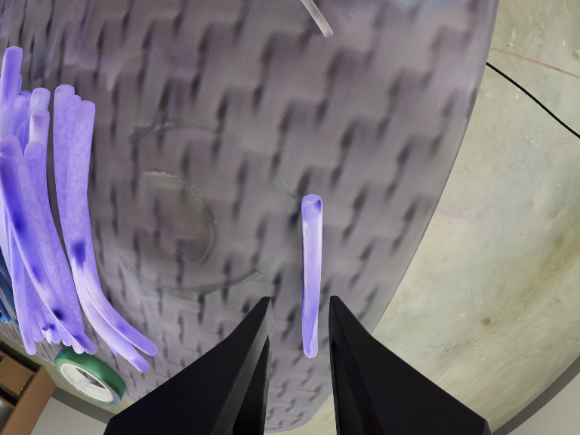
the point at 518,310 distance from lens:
107.5 cm
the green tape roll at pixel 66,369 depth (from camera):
15.6 cm
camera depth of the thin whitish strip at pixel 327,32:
7.1 cm
